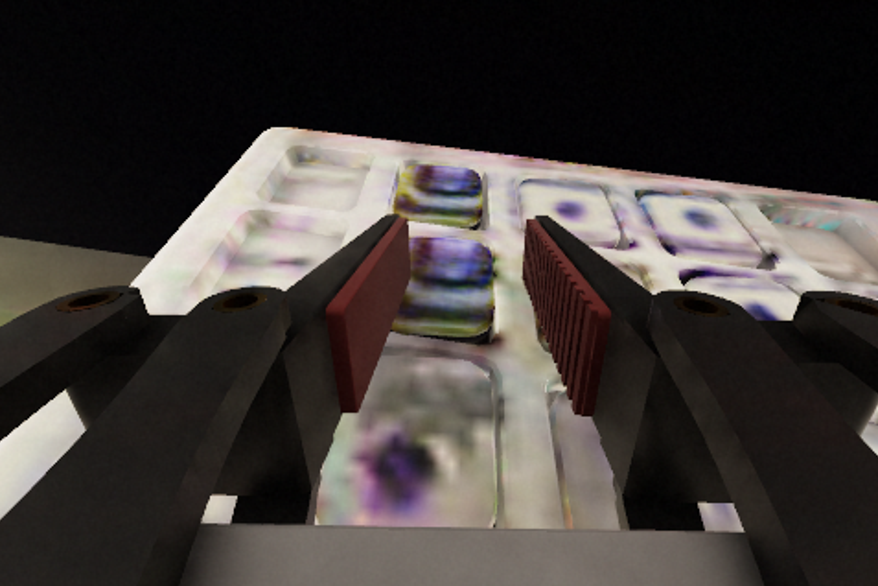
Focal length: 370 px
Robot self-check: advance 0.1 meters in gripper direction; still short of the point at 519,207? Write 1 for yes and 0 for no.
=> 0
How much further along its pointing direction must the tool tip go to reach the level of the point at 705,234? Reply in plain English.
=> In the gripper's forward direction, the gap from the tips to the point at 705,234 measures 0.044 meters.
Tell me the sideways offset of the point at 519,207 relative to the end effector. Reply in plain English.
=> With respect to the gripper tips, the lateral displacement of the point at 519,207 is 0.026 meters right.
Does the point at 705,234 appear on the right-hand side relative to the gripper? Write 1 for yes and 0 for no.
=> 1
